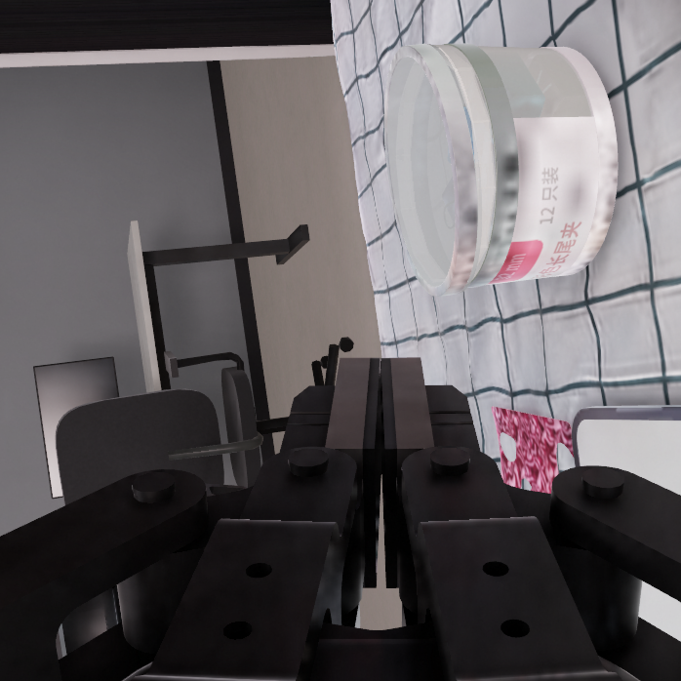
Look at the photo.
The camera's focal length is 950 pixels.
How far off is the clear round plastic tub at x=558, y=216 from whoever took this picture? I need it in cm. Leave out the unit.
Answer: 36.5
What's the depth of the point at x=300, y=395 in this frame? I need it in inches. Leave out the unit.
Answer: 6.0
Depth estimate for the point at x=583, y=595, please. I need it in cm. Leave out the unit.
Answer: 11.0
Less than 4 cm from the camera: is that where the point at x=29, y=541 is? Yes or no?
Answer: no
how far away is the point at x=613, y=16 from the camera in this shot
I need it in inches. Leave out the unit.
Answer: 14.1
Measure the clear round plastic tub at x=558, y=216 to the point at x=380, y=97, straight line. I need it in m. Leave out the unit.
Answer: 0.303
